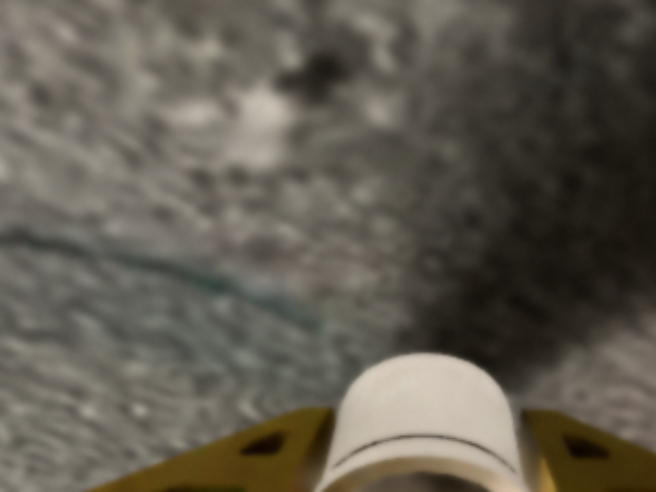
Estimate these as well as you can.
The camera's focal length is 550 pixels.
<question>camera to the point at (323, 424) distance pls
(Unit: cm)</question>
<answer>8.3</answer>
<question>camera to the point at (354, 458) distance pls
(Unit: cm)</question>
<answer>7.3</answer>
<question>camera to the point at (457, 376) distance pls
(Unit: cm)</question>
<answer>8.2</answer>
<question>camera to the point at (533, 442) distance pls
(Unit: cm)</question>
<answer>7.3</answer>
<question>camera to the point at (285, 470) distance pls
(Unit: cm)</question>
<answer>7.1</answer>
